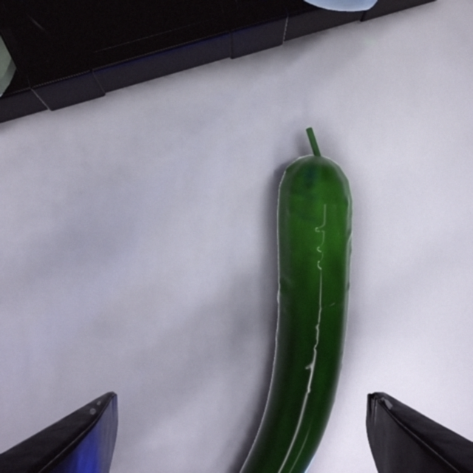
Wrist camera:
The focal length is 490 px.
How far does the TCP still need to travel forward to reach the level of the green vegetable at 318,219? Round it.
Something like 0.08 m.

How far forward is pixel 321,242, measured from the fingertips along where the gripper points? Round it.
It's 0.08 m.

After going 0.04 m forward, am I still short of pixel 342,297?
Yes.

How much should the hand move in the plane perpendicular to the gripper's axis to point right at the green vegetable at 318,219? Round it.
About 0.03 m to the right and 0.03 m up.

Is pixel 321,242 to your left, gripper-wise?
No.

